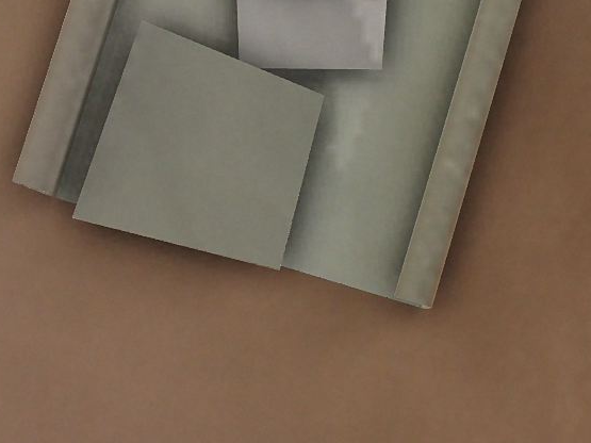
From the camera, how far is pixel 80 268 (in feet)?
0.555

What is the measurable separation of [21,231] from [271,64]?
0.128ft

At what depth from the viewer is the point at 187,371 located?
167 mm

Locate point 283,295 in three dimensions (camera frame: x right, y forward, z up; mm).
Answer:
(-1, 168, -9)

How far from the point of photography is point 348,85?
16.8cm

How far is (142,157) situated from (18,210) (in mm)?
22

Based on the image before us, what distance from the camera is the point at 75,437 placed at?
0.550ft

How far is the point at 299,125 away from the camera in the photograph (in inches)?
6.28

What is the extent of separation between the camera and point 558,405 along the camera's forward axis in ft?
0.540

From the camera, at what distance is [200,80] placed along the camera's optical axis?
160 mm

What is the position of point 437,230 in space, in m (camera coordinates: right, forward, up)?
(0.016, 0.147, -0.001)

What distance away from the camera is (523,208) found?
6.56 inches

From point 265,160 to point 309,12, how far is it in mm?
20

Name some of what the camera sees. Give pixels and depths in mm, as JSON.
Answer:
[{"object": "flat square scrap", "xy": [170, 163], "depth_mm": 157}]
